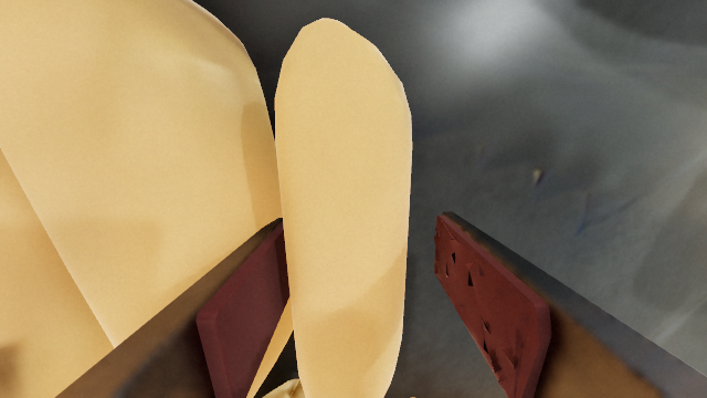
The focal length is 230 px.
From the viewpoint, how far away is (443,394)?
0.139 metres

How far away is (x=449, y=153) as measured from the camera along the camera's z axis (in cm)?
10.0

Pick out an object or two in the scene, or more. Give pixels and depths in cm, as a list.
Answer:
- elongated pastry (345, 124): 4.7 cm

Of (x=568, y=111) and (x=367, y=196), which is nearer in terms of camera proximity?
(x=367, y=196)

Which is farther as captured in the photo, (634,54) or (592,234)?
(592,234)

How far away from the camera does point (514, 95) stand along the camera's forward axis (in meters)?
0.099

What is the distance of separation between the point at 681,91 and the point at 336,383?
20.4 cm

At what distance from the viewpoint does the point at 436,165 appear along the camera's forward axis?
101 mm

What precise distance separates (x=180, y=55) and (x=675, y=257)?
267 millimetres

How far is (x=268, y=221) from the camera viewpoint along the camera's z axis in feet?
0.232

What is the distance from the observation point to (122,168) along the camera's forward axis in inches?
1.71

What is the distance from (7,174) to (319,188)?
0.061 meters

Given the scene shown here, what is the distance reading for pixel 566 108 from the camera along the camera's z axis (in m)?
0.104

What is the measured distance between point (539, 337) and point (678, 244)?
0.205m

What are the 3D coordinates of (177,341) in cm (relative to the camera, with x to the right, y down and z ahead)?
(-2.4, 1.9, 3.1)

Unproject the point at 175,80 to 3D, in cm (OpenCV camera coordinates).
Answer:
(-3.7, -2.5, 4.7)

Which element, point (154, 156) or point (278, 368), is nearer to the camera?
point (154, 156)

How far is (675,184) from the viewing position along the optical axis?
0.418 ft
